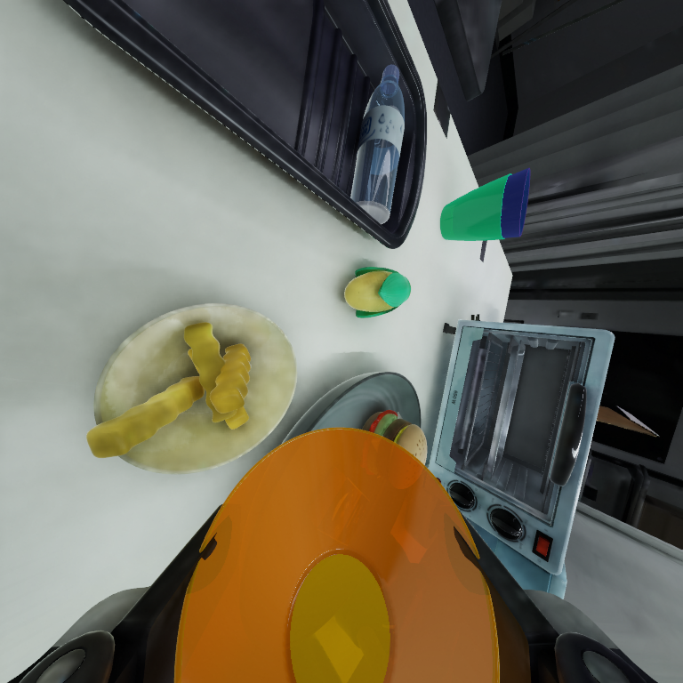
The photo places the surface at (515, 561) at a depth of 284 millimeters.
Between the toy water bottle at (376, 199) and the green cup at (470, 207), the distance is 204 millimeters.
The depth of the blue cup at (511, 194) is 246 millimeters.
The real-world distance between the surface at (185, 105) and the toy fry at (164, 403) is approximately 147 millimeters.
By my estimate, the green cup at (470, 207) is 280 millimeters from the camera.
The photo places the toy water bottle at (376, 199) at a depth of 160 millimeters.
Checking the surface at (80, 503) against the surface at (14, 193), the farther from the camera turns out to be the surface at (80, 503).
